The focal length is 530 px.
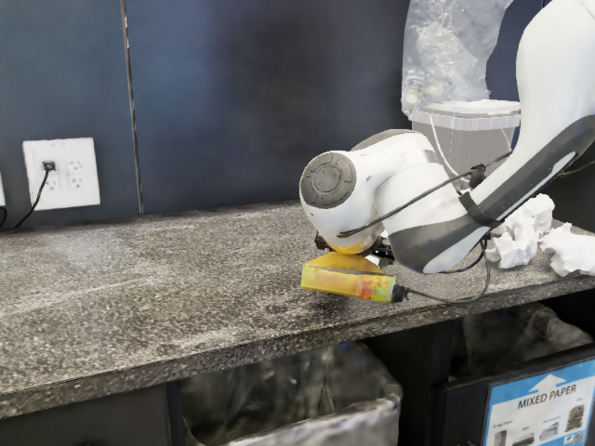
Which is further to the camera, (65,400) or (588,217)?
(588,217)

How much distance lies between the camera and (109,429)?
0.675m

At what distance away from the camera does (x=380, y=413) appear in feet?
2.936

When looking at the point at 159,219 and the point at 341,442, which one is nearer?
the point at 341,442

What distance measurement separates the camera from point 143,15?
1113 millimetres

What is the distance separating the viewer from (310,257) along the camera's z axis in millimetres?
987

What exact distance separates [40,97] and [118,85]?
156mm

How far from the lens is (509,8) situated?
4.781 feet

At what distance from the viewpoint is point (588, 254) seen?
88.2 cm

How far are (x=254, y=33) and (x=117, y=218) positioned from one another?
1.736 ft

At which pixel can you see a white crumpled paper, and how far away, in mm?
(565, 255), 881 mm

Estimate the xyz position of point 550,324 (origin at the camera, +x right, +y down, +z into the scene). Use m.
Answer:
(0.561, 0.225, 1.165)

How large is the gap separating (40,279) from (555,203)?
5.120 ft

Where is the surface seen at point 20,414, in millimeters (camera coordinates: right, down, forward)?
(-329, 228, 625)

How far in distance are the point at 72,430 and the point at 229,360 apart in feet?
0.683

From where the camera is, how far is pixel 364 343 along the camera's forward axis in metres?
1.114

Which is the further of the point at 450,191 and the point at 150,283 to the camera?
the point at 150,283

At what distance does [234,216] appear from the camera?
4.024ft
